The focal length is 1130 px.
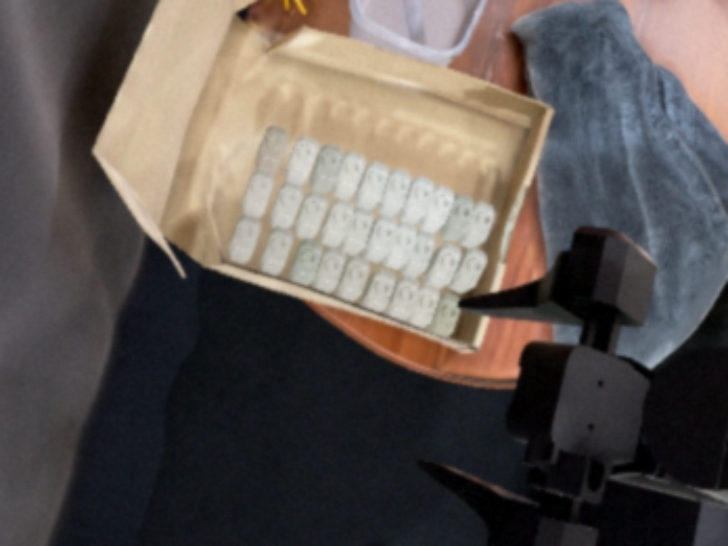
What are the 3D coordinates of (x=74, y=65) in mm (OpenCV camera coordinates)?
(-179, -128, 695)

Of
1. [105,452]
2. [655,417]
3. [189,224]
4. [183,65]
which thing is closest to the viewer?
[655,417]

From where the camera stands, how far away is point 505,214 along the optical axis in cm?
91.6

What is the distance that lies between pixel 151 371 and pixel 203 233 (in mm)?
508

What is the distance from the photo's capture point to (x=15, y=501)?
0.962 m

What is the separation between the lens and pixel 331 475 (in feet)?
4.534

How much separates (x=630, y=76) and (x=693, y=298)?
0.631 feet

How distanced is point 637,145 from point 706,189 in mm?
68

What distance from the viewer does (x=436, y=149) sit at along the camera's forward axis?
3.062ft

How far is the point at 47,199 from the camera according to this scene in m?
0.642

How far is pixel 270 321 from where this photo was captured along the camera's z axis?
140.1cm

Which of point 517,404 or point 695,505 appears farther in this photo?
point 695,505

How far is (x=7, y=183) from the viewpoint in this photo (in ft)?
1.755

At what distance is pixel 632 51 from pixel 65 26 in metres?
0.507

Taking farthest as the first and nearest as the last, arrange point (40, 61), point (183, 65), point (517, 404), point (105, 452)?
point (105, 452) > point (183, 65) > point (40, 61) > point (517, 404)

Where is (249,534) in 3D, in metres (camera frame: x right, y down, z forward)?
(-0.136, 0.313, 1.365)

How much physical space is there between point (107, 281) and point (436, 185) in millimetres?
379

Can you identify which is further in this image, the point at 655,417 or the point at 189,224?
the point at 189,224

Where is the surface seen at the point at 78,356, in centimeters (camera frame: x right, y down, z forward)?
(-25.8, 7.5, 102.9)

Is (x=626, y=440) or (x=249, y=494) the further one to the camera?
(x=249, y=494)

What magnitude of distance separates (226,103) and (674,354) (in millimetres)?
794

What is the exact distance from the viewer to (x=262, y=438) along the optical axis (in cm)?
138.1

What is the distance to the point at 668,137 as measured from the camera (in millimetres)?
935
